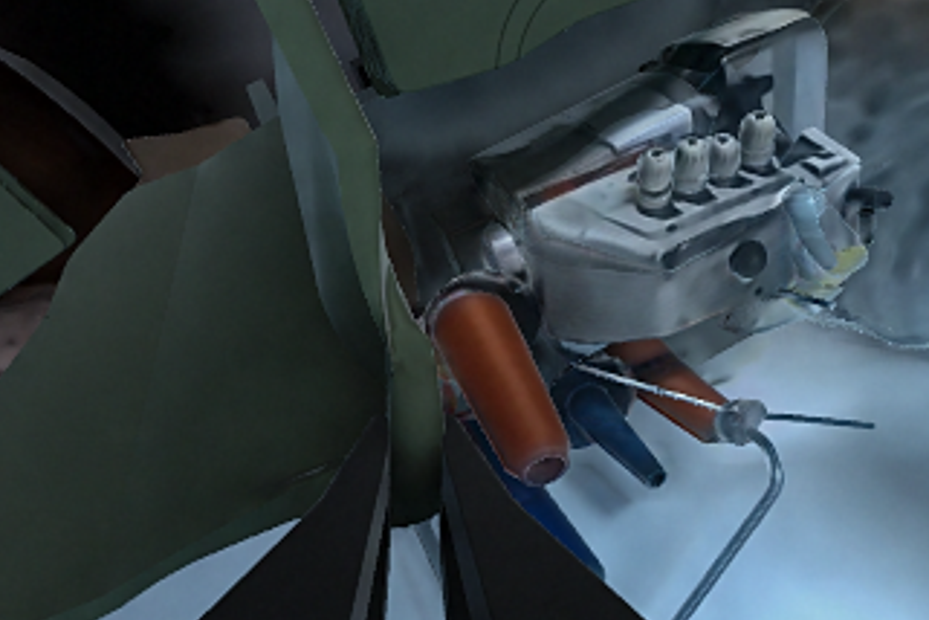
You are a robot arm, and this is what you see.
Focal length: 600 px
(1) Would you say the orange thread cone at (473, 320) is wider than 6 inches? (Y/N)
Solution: N
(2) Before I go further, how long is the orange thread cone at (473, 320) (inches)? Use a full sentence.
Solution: The maximum extent of the orange thread cone at (473, 320) is roughly 6.9 inches.
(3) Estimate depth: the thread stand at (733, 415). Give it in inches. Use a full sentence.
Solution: The thread stand at (733, 415) lies at roughly 17.6 inches from the camera.
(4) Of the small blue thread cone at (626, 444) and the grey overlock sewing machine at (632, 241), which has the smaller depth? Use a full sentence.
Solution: Weighing the small blue thread cone at (626, 444) against the grey overlock sewing machine at (632, 241) for camera distance, the nearer is the grey overlock sewing machine.
